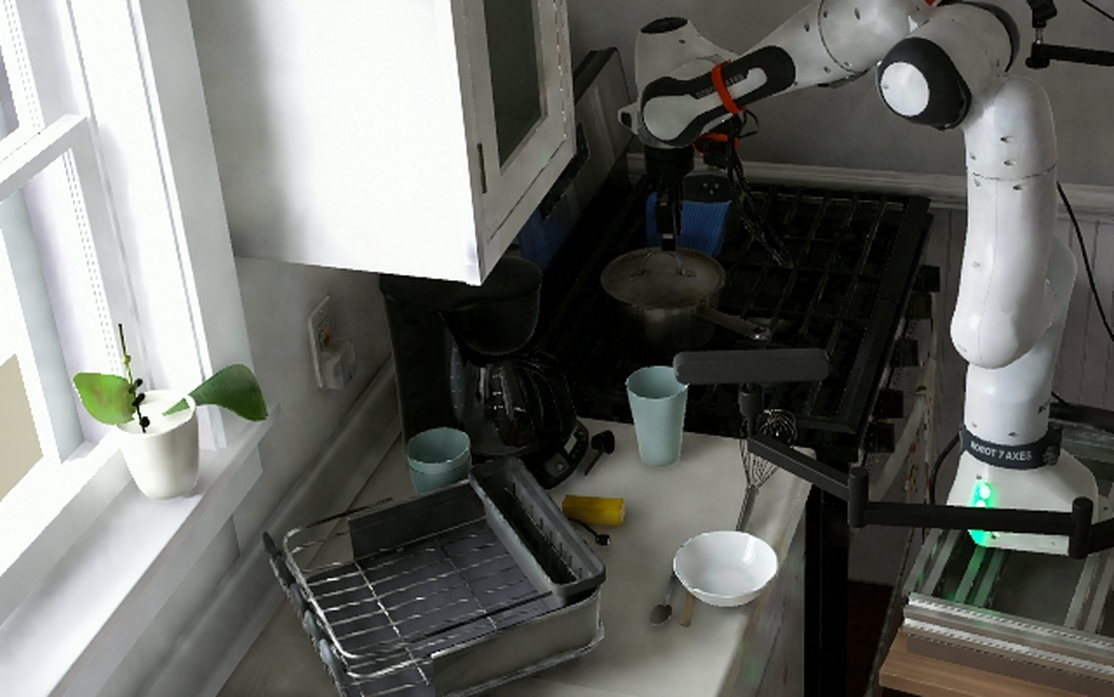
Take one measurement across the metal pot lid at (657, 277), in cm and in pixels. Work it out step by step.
True size: about 19.2 cm
Edge pixels: (600, 277), (723, 277)
Apparent size = 723 - 600 = 123 px
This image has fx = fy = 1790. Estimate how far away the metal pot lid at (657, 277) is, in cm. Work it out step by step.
Depth = focal length * true size / apparent size = 1790 * 19.2 / 123 = 279.4 cm
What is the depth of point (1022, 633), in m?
2.290
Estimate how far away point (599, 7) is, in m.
3.327
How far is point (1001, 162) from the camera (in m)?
2.184
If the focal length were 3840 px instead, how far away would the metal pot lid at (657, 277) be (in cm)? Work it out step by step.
Depth = focal length * true size / apparent size = 3840 * 19.2 / 123 = 599.4 cm
